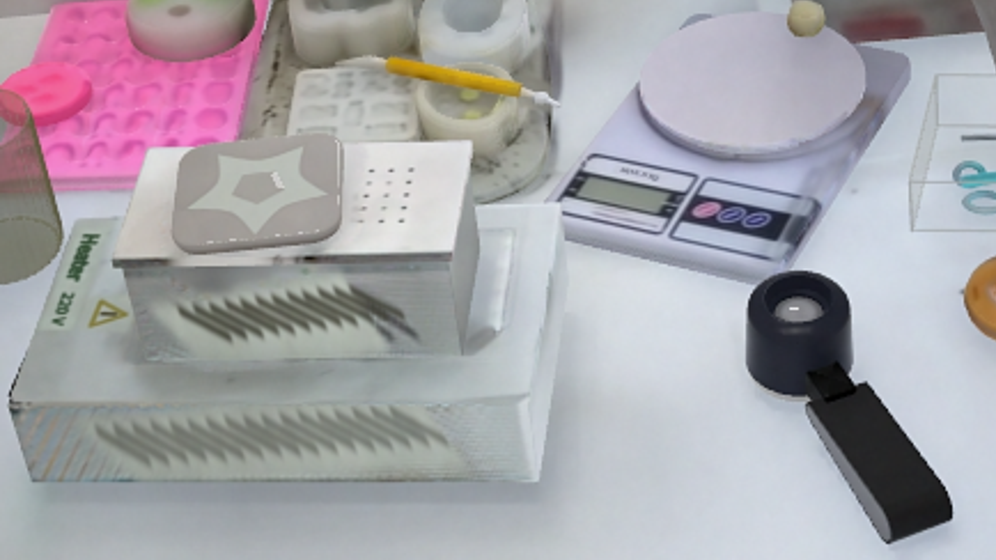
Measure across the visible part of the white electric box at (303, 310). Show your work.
True size ≈ 25.0 cm
Edge pixels: (41, 310), (563, 310)
Size in pixels = 563 − 41 = 522 px
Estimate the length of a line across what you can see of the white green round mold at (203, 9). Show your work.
True size ≈ 7.6 cm
Edge pixels: (126, 25), (253, 0)
Size in pixels = √((253 − 126)² + (25 − 0)²) = 129 px
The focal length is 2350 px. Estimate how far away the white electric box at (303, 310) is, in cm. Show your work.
Depth = focal length × true size / size in pixels = 2350 × 25.0 / 522 = 112.5 cm
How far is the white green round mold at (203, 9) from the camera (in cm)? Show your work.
Depth = focal length × true size / size in pixels = 2350 × 7.6 / 129 = 138.4 cm
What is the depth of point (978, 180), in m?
1.234
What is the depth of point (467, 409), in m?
1.051
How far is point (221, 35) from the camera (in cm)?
137.9
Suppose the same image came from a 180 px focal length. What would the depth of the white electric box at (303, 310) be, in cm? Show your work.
Depth = focal length × true size / size in pixels = 180 × 25.0 / 522 = 8.6 cm
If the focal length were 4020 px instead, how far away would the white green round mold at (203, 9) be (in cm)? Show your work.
Depth = focal length × true size / size in pixels = 4020 × 7.6 / 129 = 236.8 cm
